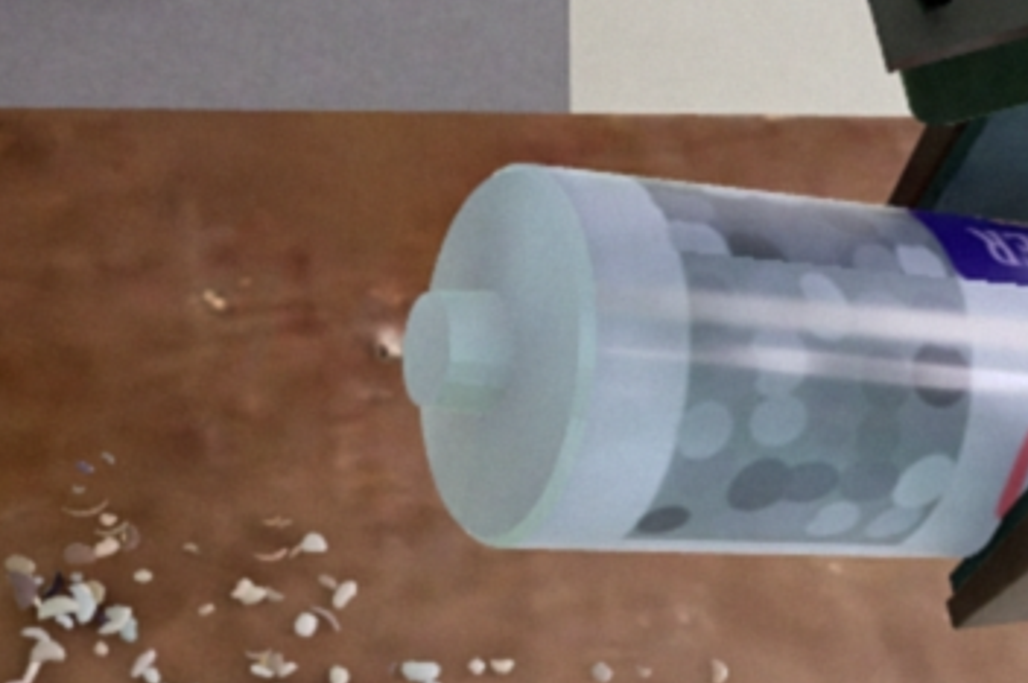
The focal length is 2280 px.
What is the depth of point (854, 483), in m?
0.282
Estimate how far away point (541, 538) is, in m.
0.271
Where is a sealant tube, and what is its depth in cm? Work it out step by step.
Position in the image: (927, 348)
Edges: (749, 553), (792, 195)
Apparent span = sqrt((792 - 749)^2 + (553 - 195)^2) = 361 px
True span ≈ 4.5 cm
Depth = focal length * true span / apparent span = 2280 * 4.5 / 361 = 28.4 cm
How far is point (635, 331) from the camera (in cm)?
26.1
